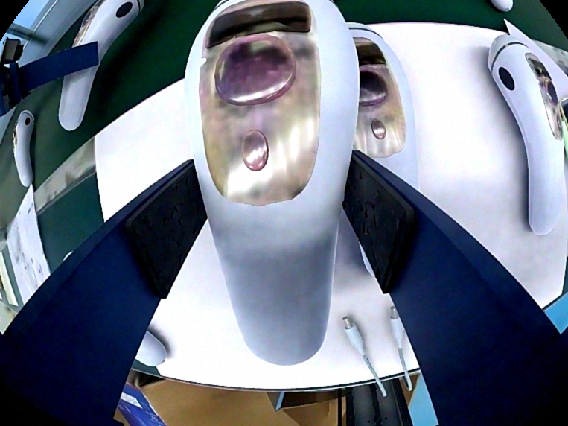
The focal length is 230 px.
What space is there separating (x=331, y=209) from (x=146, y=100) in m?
0.240

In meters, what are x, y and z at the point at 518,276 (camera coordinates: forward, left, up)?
(0.140, -0.242, -0.066)

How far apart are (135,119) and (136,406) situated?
2.165 ft

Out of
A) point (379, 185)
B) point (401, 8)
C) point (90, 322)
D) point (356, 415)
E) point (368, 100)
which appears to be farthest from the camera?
point (356, 415)

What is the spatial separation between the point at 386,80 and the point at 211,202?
0.112 m

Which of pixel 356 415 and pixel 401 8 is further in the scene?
pixel 356 415

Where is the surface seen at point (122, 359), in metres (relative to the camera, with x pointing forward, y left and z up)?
(0.034, 0.035, -0.032)

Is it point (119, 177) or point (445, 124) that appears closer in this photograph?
point (445, 124)

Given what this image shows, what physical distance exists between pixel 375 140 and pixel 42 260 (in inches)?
23.49

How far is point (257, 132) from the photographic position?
60mm

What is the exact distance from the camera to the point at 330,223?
0.072m

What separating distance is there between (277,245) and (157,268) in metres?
0.036

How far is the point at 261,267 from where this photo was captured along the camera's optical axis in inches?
2.84

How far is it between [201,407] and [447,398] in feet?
1.333

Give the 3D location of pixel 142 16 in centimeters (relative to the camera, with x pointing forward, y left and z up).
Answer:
(19.9, 20.6, 28.6)

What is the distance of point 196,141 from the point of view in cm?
7.0

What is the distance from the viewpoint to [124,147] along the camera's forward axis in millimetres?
203

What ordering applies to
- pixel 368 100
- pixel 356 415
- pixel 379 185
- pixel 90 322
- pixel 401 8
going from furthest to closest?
pixel 356 415, pixel 401 8, pixel 368 100, pixel 379 185, pixel 90 322

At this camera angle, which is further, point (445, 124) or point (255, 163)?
point (445, 124)

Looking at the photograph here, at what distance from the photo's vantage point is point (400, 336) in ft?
0.522

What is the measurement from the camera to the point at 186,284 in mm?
203

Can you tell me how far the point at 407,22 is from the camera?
0.142 metres

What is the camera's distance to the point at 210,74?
0.061m
